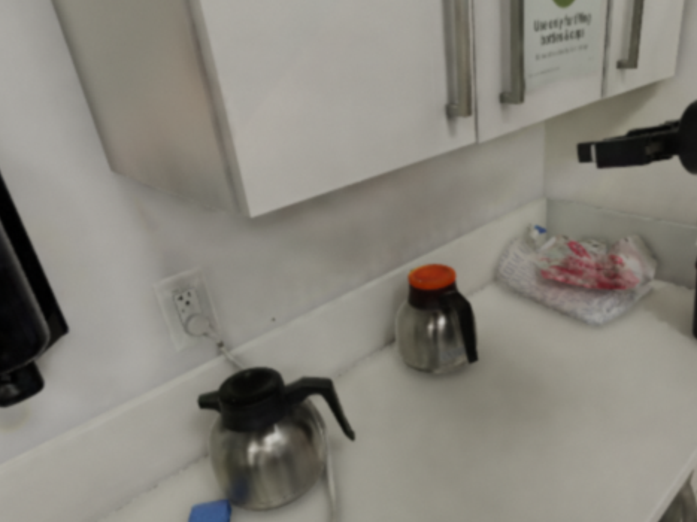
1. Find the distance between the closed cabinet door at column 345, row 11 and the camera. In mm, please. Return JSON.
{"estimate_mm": 584}
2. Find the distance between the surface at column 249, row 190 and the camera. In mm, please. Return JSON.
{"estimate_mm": 564}
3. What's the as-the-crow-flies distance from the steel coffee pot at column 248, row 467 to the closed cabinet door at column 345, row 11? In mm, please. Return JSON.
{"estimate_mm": 590}
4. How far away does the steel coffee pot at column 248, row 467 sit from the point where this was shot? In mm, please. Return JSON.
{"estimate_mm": 804}
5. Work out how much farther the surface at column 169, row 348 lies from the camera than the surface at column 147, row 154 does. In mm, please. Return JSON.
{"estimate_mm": 220}
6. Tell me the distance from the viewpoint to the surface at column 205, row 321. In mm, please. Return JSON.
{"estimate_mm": 917}
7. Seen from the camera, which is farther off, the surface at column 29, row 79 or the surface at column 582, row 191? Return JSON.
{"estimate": "surface at column 582, row 191"}
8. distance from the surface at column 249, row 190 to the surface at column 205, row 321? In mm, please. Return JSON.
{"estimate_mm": 407}
